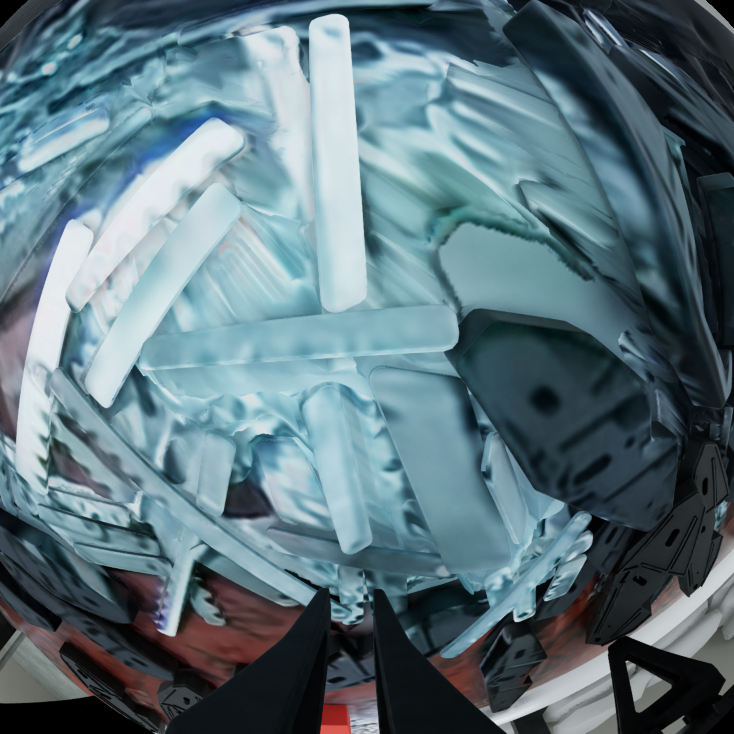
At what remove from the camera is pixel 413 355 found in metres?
0.075

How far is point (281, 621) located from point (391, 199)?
0.540 ft

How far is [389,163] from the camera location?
0.231ft

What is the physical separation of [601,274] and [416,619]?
0.463 feet

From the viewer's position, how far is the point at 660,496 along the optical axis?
0.085 meters

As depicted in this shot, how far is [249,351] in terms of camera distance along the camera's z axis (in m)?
0.072

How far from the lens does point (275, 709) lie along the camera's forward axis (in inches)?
1.56

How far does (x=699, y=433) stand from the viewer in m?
0.114

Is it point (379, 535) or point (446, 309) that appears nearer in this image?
point (446, 309)

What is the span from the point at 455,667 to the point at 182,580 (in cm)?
15.7

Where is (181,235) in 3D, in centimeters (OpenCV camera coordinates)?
(-4.8, -3.4, 7.5)

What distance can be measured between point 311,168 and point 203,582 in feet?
0.494

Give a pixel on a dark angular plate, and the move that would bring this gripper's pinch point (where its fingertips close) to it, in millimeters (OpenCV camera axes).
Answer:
(509, 680), offset (93, 111, 34)

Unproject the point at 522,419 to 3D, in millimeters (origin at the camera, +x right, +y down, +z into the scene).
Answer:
(32, 11, 66)

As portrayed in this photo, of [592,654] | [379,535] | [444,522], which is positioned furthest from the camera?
[592,654]

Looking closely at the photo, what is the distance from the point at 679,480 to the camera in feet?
0.372

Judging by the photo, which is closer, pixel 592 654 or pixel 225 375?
pixel 225 375

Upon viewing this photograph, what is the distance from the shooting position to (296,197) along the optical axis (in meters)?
0.066
